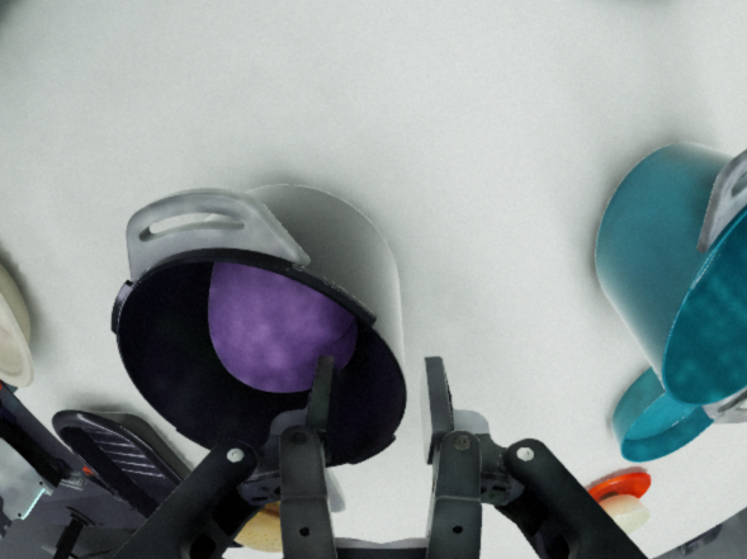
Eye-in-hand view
Out of the black grill tray near (x=142, y=468) and the teal cooking pot near (x=714, y=264), which is closer to the end effector?
The teal cooking pot
Which ways, and how much each, should the gripper shift so its fingertips land on pixel (x=500, y=533), in centimetres?
Right 14.0 centimetres; down 33.6 centimetres; forward 5.8 centimetres
Side offset from my fingertips to pixel (x=259, y=102), in centimetres?
Left 5.5 centimetres
quick one: wrist camera frame, up or down for the fingers to point at pixel (x=259, y=102)
Up
how far left-right is pixel (x=681, y=13) relative to the hand
(in centimetres)
Right 15.2 centimetres
What's the forward offset of pixel (x=681, y=13) from the fingertips along the tool axis, in centimetres?
About 5.6 centimetres
Do the fingers need to come up or go down in the wrist cam's view to aim at pixel (x=681, y=13)?
Up
How far does the arm still need to advance before the fingertips are even with pixel (x=259, y=102), in centimetres?
About 6.6 centimetres
